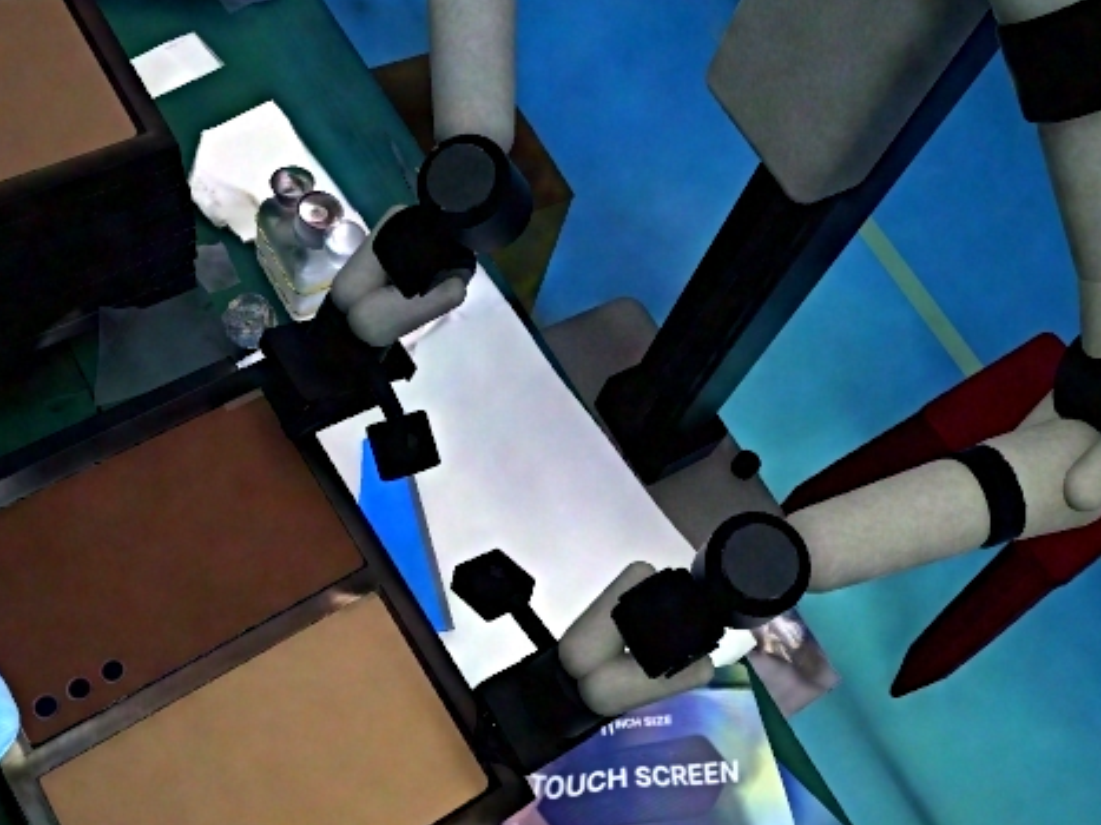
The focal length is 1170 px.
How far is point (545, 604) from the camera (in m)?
1.035
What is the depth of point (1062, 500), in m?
0.718
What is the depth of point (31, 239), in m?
0.913
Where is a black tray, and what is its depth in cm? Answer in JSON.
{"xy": [512, 797], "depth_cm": 82.9}
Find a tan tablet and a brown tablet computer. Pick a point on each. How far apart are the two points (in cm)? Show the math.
Tan tablet: at (251, 802), depth ≈ 79.9 cm
Brown tablet computer: at (244, 540), depth ≈ 87.1 cm
Gap across the image ≈ 17.5 cm
Depth gap = 87.1 - 79.9 = 7.2 cm
Distance = √(gap across the image² + depth gap²) = √(17.5² + 7.2²) = 18.9 cm
